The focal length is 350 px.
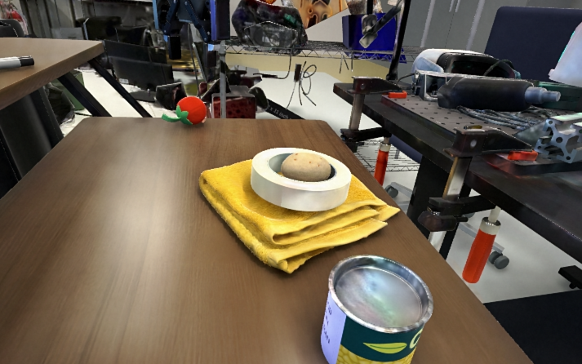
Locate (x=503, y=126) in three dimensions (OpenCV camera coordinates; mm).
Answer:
(307, -81, 500)

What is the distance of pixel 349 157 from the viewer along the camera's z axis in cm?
55.1

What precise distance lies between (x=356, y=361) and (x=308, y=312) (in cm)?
6.4

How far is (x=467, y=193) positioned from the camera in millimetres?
532

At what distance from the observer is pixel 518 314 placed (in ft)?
2.845

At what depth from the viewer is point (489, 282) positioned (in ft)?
4.446

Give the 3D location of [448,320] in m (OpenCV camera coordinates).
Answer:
(0.125, 0.110, 0.275)

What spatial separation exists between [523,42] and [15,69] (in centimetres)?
158.5

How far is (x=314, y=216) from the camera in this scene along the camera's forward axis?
0.359m

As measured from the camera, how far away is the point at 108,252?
0.315m

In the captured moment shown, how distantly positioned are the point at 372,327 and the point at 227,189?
0.226 m

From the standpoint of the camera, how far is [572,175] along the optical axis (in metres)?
0.387

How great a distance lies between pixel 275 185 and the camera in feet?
1.139

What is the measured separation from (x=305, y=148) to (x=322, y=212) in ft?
0.737

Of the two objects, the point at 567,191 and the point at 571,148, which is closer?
the point at 567,191

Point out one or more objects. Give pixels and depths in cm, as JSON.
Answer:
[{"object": "white tape roll", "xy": [281, 189], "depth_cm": 34.6}, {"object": "corn can", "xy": [376, 291], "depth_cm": 23.1}, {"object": "red tomato", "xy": [194, 105], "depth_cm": 60.1}]

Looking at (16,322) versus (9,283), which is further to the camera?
(9,283)

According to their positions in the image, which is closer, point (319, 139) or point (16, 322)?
point (16, 322)
